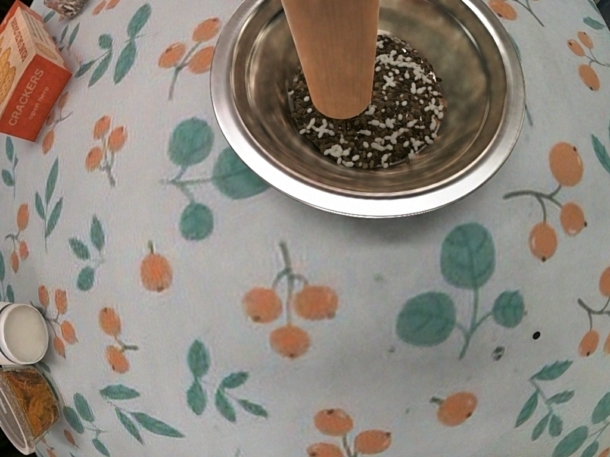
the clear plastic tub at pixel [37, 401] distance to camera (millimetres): 160
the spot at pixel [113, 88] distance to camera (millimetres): 172
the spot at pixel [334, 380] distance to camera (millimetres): 145
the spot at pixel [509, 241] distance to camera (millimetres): 131
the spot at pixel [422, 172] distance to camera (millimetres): 110
